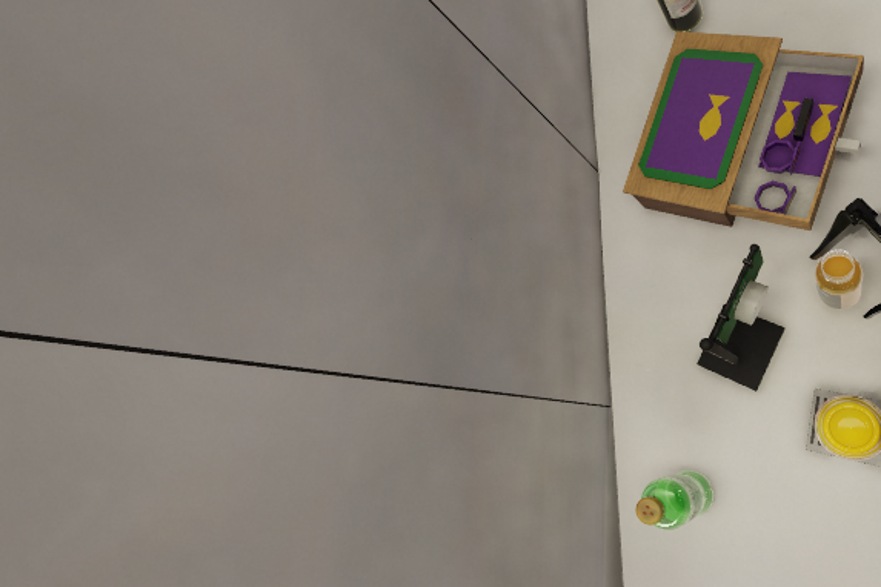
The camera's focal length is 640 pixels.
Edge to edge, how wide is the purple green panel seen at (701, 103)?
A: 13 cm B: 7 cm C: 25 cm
A

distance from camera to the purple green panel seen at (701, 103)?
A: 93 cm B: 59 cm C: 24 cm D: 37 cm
A

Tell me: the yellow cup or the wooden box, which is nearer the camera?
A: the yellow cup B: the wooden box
A

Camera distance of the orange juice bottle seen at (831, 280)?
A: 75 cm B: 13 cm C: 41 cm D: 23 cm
A

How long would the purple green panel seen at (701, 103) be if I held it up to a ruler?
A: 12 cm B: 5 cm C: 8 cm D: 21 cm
D

